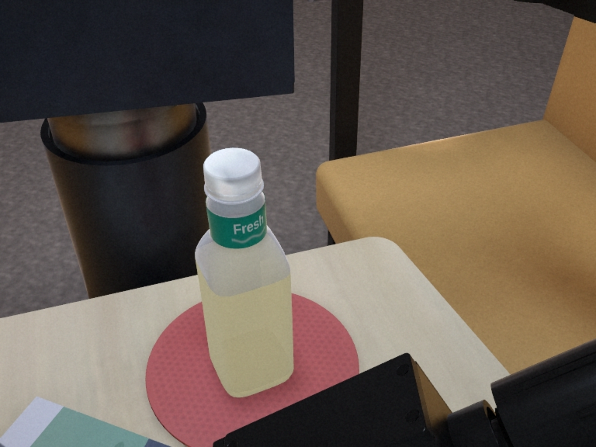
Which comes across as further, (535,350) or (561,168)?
(561,168)

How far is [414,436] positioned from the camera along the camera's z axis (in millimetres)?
232

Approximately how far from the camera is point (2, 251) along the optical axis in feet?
5.876

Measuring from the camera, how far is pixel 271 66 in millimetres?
552

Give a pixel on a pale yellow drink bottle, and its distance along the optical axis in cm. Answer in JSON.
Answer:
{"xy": [243, 265], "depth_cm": 46.0}

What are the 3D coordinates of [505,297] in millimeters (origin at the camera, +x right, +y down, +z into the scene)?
(321, 115, 1051)

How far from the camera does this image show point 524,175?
1.303 m

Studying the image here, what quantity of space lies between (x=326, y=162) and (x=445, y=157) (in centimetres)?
23.9

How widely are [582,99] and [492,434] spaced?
48.82 inches

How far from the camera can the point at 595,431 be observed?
0.234 metres

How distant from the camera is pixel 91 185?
61.1 cm

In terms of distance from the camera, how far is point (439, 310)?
61.6 cm

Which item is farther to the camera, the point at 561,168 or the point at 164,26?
the point at 561,168

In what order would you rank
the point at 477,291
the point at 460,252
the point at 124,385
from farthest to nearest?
the point at 460,252 → the point at 477,291 → the point at 124,385

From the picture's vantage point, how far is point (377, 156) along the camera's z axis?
136.8cm

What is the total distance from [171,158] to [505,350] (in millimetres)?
593

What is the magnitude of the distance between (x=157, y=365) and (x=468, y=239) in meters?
0.726

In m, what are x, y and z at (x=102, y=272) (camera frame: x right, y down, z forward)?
(-0.197, 0.050, 0.685)
